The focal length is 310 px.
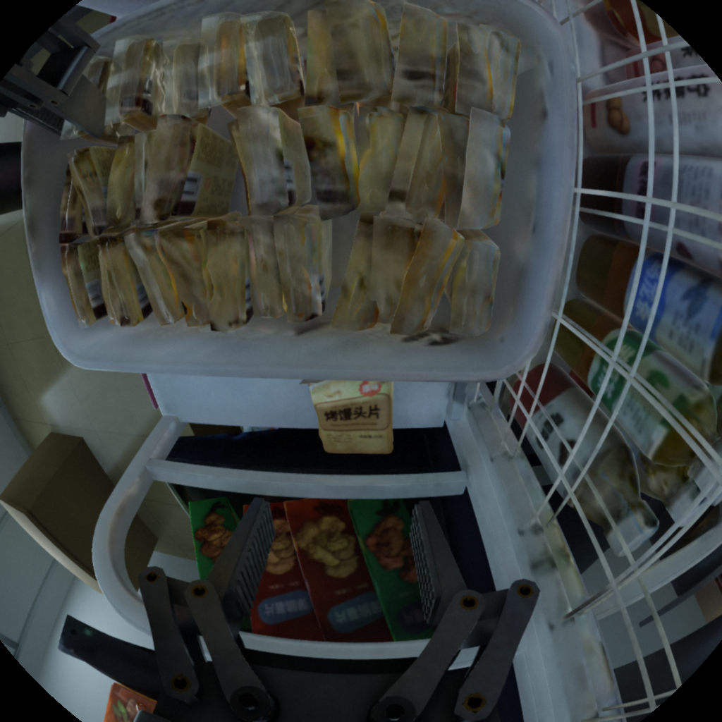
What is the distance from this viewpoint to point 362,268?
148 millimetres

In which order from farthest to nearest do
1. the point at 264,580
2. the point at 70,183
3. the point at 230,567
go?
the point at 264,580
the point at 70,183
the point at 230,567

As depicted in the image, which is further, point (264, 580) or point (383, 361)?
point (264, 580)

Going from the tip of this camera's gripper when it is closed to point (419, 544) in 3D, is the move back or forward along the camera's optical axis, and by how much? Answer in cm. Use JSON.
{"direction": "back", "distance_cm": 3.0}

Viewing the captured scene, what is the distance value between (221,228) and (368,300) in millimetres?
82

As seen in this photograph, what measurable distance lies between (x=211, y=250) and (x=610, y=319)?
0.260 metres

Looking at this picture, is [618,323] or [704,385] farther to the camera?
[618,323]

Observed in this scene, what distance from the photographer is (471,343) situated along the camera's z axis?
0.175 metres

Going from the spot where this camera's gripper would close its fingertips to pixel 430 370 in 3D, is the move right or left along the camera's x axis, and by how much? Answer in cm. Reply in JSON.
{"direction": "right", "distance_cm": 4.4}

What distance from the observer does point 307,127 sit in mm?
109

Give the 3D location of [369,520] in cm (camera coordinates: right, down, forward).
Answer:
(0.9, 15.7, 28.1)

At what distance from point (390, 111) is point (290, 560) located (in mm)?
345

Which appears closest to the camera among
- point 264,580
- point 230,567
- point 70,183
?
point 230,567

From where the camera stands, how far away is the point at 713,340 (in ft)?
0.276

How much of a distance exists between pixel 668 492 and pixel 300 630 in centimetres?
29.5

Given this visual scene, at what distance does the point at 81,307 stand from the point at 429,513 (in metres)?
0.237

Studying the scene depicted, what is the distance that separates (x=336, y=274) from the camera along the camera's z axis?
0.698 ft

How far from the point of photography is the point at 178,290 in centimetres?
14.7

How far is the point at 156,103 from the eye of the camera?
110 mm

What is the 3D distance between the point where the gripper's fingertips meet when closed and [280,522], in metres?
0.197

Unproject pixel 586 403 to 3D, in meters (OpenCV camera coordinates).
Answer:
(0.166, 0.031, 0.189)

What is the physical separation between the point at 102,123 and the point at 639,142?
0.328 meters

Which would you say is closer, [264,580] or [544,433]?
[544,433]

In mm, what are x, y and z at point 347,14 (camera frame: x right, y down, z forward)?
(-6, -156, 79)

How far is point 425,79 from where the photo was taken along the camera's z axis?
9.7 centimetres

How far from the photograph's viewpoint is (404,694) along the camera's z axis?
0.150 ft

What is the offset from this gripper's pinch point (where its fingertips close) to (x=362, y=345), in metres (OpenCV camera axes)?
(0.010, -0.084, 0.026)
